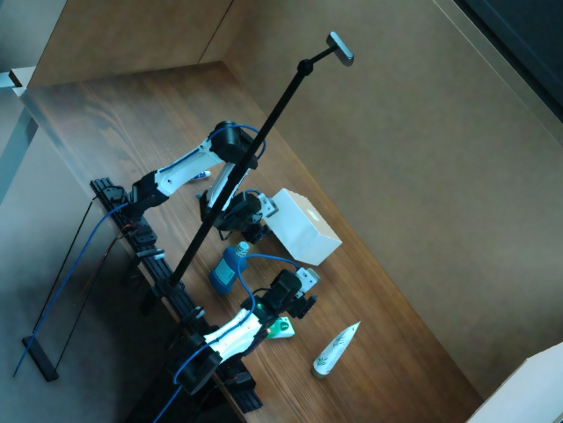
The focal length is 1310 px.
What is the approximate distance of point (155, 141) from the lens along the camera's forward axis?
388.2 cm

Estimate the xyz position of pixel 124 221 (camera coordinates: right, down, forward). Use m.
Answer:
(-0.425, 0.027, 3.536)

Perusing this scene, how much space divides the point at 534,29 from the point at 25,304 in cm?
206.6

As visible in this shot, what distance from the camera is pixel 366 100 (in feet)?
12.844

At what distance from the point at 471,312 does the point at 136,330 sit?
3.937ft

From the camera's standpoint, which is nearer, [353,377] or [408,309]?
[353,377]

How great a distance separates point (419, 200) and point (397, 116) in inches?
10.00

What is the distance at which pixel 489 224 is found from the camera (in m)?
3.664

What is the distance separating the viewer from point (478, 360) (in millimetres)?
3774

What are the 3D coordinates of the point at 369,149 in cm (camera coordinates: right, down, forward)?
(26.4, -18.7, 393.9)

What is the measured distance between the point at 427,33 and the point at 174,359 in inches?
49.06

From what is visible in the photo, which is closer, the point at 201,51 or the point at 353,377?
the point at 353,377

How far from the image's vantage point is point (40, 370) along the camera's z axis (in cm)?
405.0

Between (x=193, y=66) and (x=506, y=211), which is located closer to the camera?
(x=506, y=211)

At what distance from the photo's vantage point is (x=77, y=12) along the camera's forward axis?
3.637m

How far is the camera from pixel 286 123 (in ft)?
13.680

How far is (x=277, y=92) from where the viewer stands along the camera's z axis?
417.3cm

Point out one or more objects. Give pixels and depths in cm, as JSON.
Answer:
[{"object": "blue mouthwash bottle", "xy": [220, 283], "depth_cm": 355.2}]
